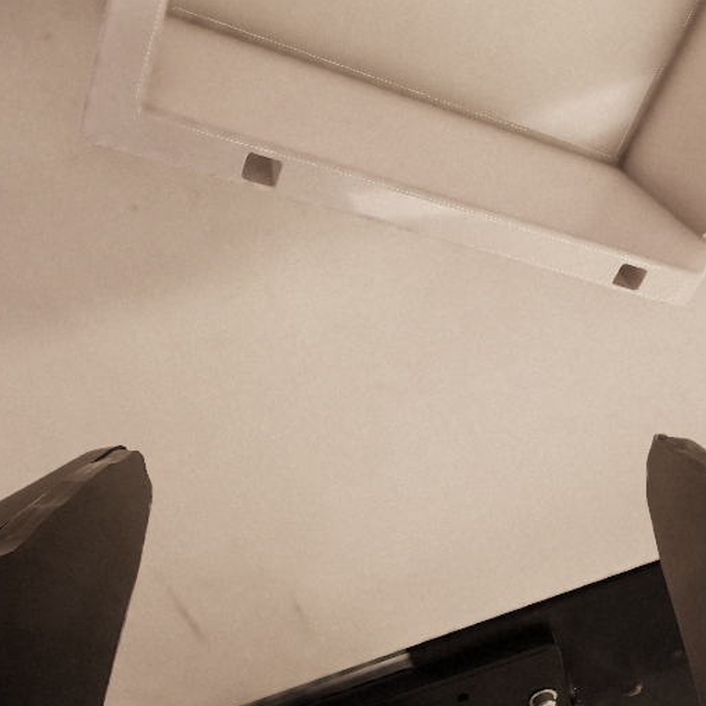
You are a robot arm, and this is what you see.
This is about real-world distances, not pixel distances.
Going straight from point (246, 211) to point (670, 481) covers 164 mm.
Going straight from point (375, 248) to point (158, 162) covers 70 mm.
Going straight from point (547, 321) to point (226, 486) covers 129 mm.
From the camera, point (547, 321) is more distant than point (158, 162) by 49 mm.
